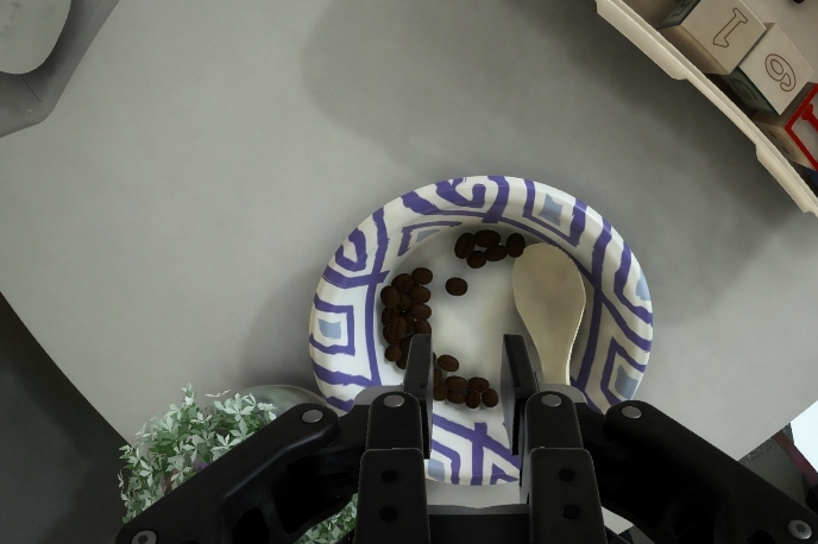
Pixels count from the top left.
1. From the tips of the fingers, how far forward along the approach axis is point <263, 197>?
Looks like 0.073 meters.
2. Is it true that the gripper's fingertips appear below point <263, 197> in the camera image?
Yes.
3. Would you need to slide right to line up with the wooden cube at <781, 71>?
yes
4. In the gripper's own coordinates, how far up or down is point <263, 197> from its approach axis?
In the gripper frame, the vertical correction needed to align with point <263, 197> is 0.046 meters up.
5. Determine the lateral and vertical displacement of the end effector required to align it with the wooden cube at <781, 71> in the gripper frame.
It's 0.133 meters to the right and 0.112 meters up.
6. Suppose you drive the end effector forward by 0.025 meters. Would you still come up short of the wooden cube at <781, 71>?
yes
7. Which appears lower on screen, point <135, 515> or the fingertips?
In the image, point <135, 515> appears lower than the fingertips.
